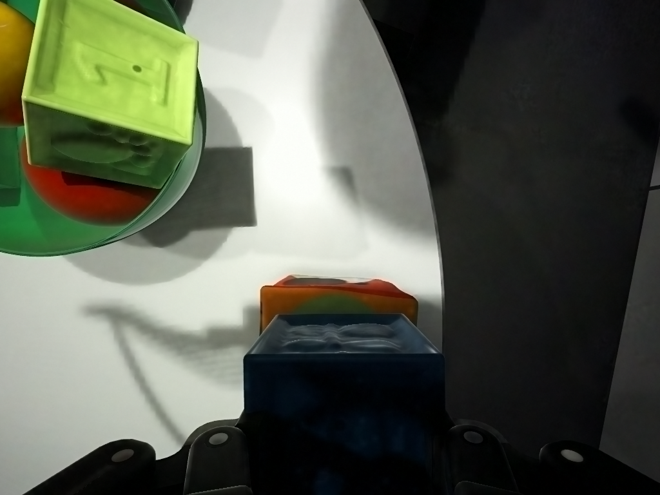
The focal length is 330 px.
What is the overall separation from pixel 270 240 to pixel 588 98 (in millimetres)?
1192

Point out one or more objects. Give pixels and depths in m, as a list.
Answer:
- blue block (334, 398): 0.092 m
- yellow-green block (104, 76): 0.125 m

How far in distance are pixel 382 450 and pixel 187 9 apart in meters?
0.296

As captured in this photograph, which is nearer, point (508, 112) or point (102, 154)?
point (102, 154)

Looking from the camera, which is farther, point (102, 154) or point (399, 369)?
point (102, 154)

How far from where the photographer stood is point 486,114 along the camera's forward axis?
98.8 cm

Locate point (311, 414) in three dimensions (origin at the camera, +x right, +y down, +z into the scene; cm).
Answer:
(-0.5, 4.6, 9.2)

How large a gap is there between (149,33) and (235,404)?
0.229m

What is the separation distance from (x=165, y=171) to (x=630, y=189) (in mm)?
1297

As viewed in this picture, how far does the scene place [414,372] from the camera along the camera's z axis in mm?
92

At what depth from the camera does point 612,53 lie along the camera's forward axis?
99.7cm

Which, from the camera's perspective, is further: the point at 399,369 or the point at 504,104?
the point at 504,104

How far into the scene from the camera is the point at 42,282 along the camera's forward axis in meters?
0.240

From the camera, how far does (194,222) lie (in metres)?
0.242

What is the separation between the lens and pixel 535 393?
997mm

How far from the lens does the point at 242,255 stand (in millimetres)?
243

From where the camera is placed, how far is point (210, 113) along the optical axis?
0.793ft

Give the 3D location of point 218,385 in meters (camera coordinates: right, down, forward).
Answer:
(-0.082, 0.101, 0.244)
